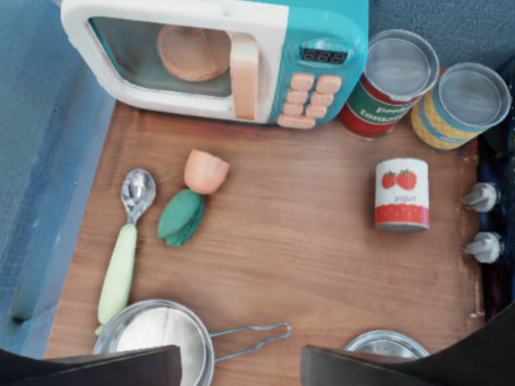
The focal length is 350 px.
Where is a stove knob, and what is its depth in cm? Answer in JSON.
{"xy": [486, 200], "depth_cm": 32.9}
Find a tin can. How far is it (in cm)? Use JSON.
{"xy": [457, 120], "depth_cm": 31.7}
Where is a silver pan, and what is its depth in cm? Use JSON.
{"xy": [145, 325], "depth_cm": 31.7}
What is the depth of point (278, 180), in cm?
35.6
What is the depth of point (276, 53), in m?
0.253
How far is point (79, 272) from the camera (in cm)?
32.8
